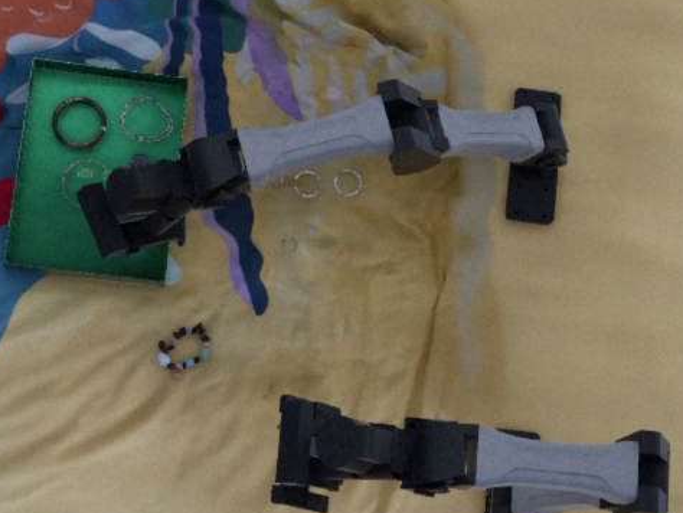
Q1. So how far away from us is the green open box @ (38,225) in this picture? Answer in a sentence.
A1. I'd estimate 209 cm.

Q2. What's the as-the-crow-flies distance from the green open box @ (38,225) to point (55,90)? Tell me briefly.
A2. Straight line: 20 cm.

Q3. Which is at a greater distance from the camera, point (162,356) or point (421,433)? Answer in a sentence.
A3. It's point (162,356).

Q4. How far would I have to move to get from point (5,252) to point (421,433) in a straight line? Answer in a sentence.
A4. That's roughly 69 cm.

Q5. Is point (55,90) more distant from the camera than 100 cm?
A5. yes

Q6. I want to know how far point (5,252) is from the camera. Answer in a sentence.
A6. Its depth is about 205 cm.

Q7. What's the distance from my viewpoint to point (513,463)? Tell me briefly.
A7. Somewhere near 165 cm.

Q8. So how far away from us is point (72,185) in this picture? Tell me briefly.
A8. About 211 cm from the camera.

